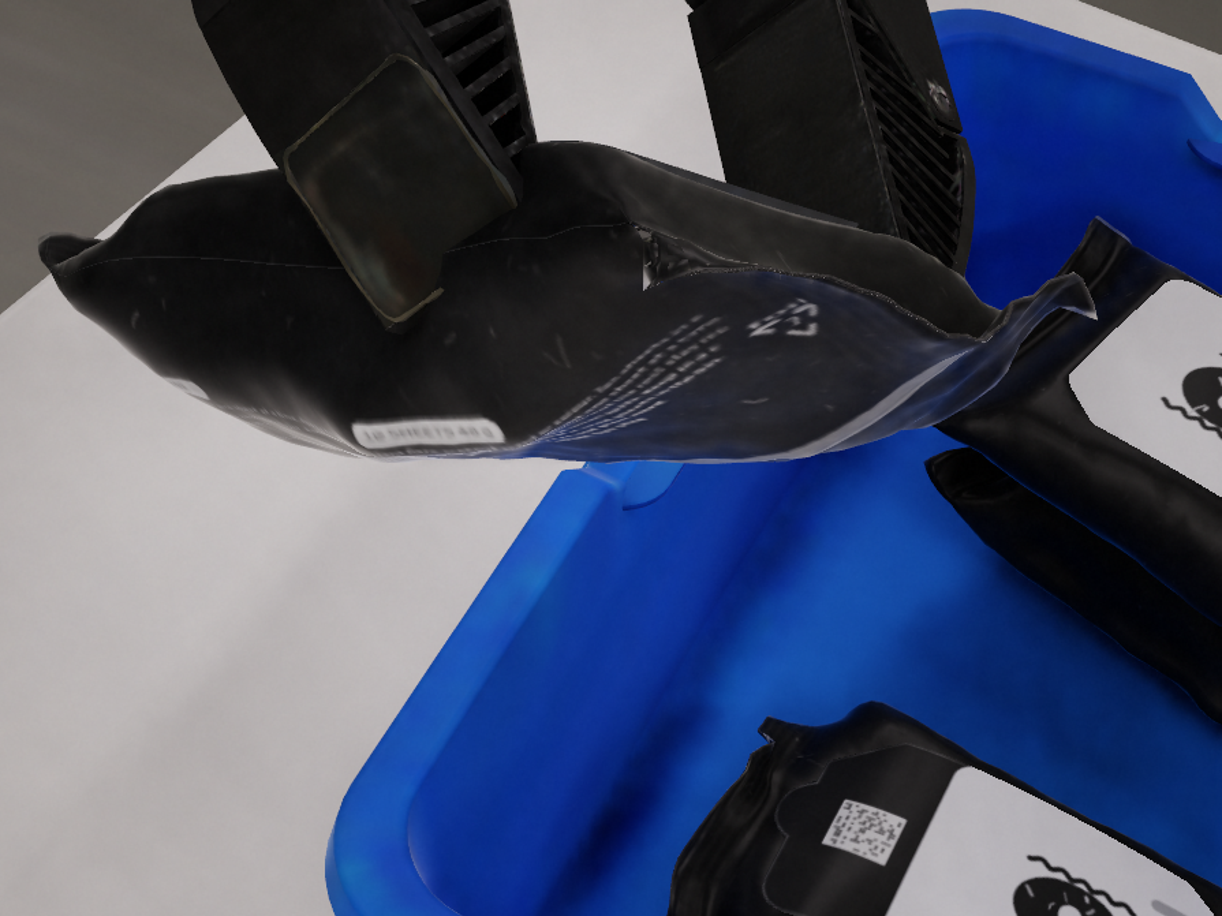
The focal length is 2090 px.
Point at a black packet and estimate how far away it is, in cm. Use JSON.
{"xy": [780, 292], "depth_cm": 21.5}
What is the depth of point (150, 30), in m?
1.870
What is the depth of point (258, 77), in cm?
23.3
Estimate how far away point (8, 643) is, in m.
0.488
